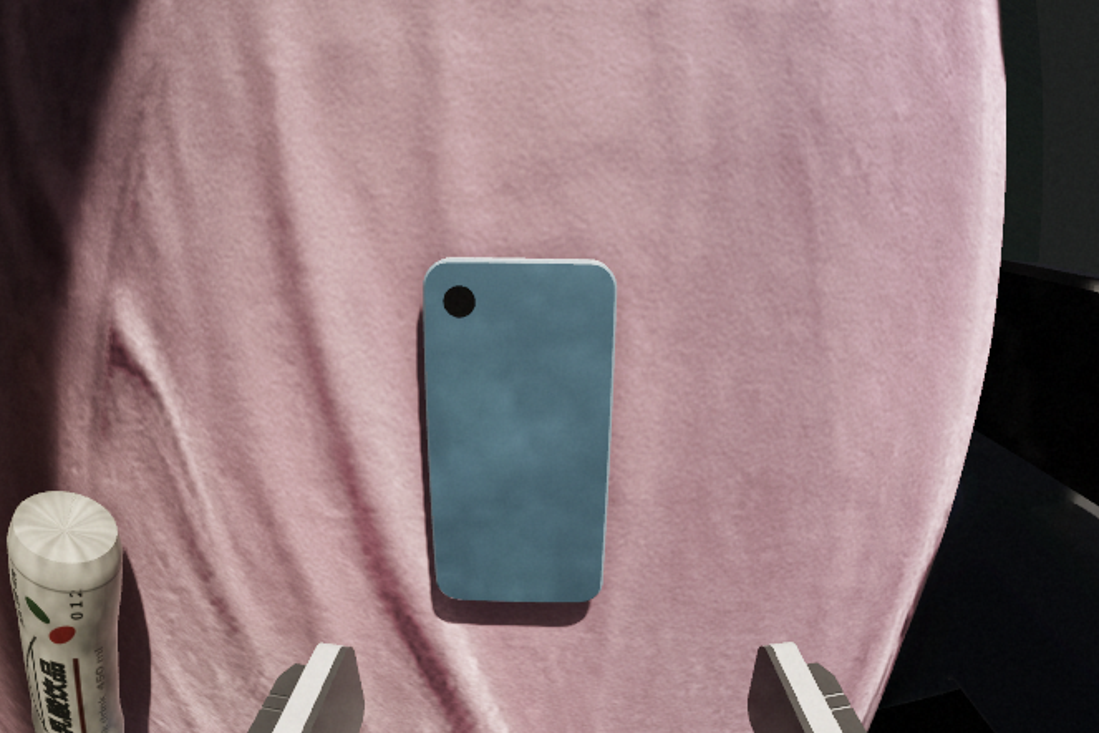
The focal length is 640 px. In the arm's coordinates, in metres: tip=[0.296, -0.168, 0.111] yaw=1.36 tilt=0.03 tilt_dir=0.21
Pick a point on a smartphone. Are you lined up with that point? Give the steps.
Smartphone: pixel (552, 430)
Going straight down, the gripper lands at: (550, 456)
Gap right in the picture ≈ 0.001 m
Gap up in the picture ≈ 0.010 m
Picture right, in the arm's axes = (cos(yaw), sin(yaw)) = (cos(1.36), sin(1.36)) = (0.209, 0.978)
Picture up, in the arm's axes = (-sin(yaw), cos(yaw)) = (-0.978, 0.209)
Move = gap right * picture right + gap up * picture up = 0.001 * (0.209, 0.978) + 0.010 * (-0.978, 0.209) = (-0.010, 0.003) m
Target = tip + move = (0.296, -0.168) + (-0.010, 0.003) = (0.286, -0.165) m
Length of the move = sqrt((-0.010)^2 + 0.003^2) = 0.010 m
Lined up (within 0.02 m)? 0.010 < 0.02, so yes
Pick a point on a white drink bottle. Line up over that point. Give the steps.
White drink bottle: pixel (72, 684)
Going straight down, the gripper lands at: (550, 456)
Gap right in the picture ≈ -0.243 m
Gap up in the picture ≈ -0.128 m
Picture right, in the arm's axes = (cos(yaw), sin(yaw)) = (cos(1.36), sin(1.36)) = (0.209, 0.978)
Picture up, in the arm's axes = (-sin(yaw), cos(yaw)) = (-0.978, 0.209)
Move = gap right * picture right + gap up * picture up = -0.243 * (0.209, 0.978) + (-0.128) * (-0.978, 0.209) = (0.074, -0.264) m
Target = tip + move = (0.296, -0.168) + (0.074, -0.264) = (0.370, -0.432) m
Length of the move = sqrt(0.074^2 + (-0.264)^2) = 0.274 m
Already lined up (within 0.02 m)? 0.274 >= 0.02, so no
